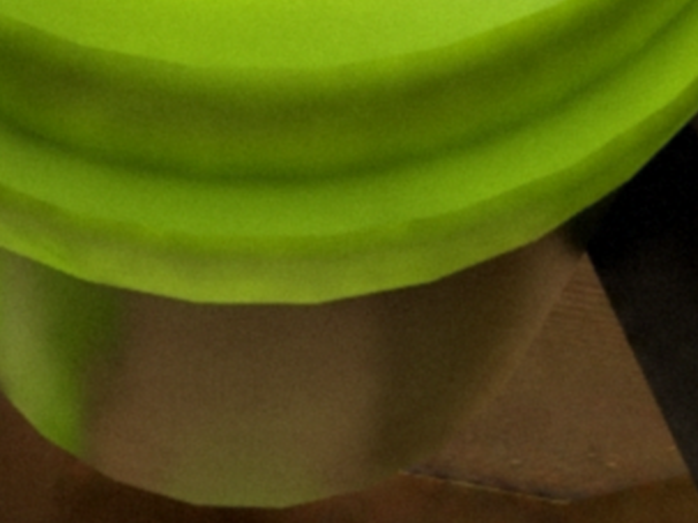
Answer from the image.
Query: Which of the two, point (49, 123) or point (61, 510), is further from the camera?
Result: Point (61, 510)
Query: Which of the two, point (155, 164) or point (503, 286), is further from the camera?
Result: Point (503, 286)
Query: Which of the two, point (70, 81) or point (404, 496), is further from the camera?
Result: Point (404, 496)
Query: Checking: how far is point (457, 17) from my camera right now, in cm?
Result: 6.3 centimetres
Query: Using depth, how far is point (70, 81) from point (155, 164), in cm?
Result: 0.6 centimetres
